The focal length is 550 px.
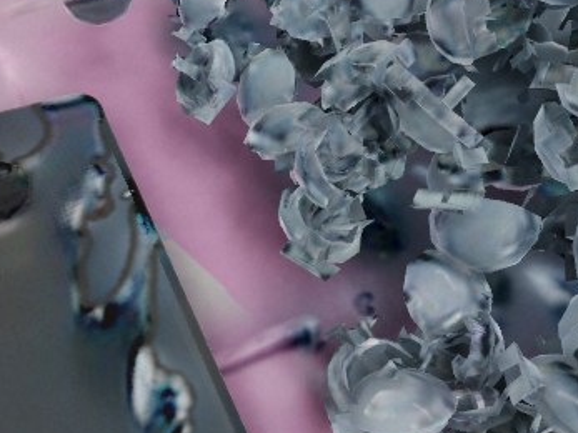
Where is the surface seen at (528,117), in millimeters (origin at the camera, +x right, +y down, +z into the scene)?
(74, -31, 206)

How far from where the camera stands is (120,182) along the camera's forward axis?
0.159 meters

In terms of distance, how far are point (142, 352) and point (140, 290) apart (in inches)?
0.69

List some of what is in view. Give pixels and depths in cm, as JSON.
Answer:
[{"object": "black phone", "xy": [25, 212], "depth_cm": 14.7}]

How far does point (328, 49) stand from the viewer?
0.181 meters

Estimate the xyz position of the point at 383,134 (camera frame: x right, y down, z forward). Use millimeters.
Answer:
(22, -21, 160)

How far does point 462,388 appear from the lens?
129mm

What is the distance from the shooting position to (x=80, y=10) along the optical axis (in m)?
0.185

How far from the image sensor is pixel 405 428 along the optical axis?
118 mm

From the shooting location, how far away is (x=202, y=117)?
0.166m

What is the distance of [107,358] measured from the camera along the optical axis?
0.124m

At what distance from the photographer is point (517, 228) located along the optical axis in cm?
13.7
